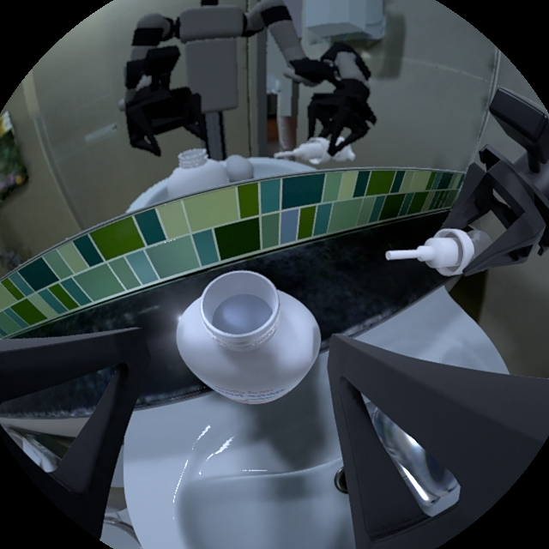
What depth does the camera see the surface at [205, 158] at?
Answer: 14.5 cm, roughly.
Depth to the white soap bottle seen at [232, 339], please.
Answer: I'd say 8.2 cm.
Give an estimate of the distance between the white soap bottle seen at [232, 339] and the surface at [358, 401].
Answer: 5.2 cm or so.
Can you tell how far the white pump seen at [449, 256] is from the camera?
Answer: Roughly 13.9 cm.
